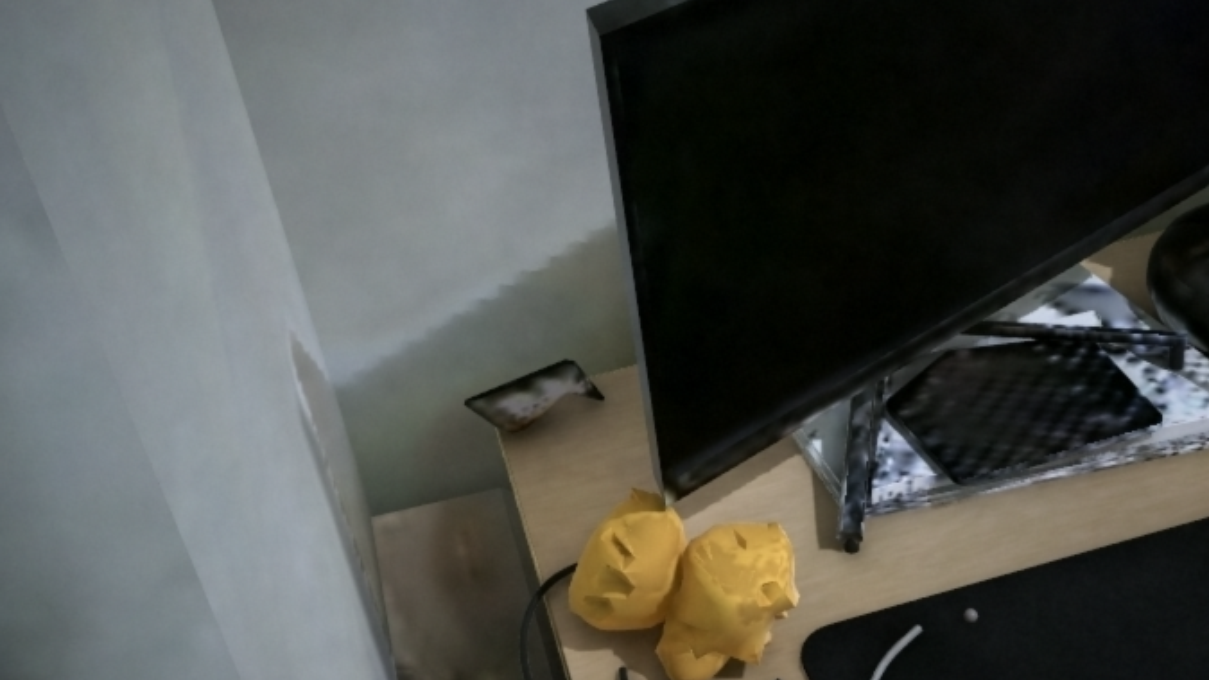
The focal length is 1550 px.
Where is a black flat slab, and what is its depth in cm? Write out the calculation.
Pixel: (1069, 406)
Edges: (907, 432), (1122, 370)
Size in pixels = √((1122 - 907)² + (432 - 370)²) = 224 px
Real size ≈ 16.8 cm
Depth = focal length · real size / size in pixels = 1550 · 16.8 / 224 = 116.2 cm
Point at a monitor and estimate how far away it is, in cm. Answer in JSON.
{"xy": [799, 284], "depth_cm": 94.2}
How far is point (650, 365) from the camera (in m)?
0.900
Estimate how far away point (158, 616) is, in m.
0.526
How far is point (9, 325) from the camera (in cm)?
45.3
